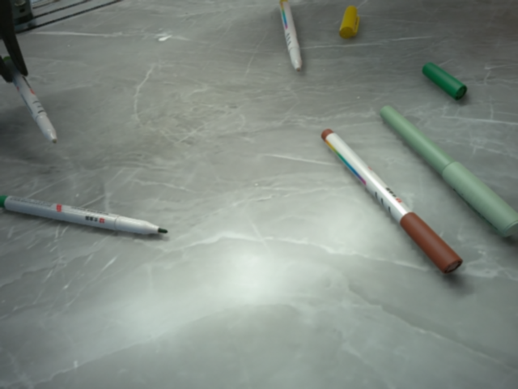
The real-world distance between the white pen seen at (39, 120) and the reddish-brown cylinder seen at (441, 261) is approximately 29.4 centimeters.
The span of the reddish-brown cylinder seen at (441, 261) from edge to edge is 1.2 centimeters.
The longest measurement of the reddish-brown cylinder seen at (441, 261) is around 4.1 centimeters.
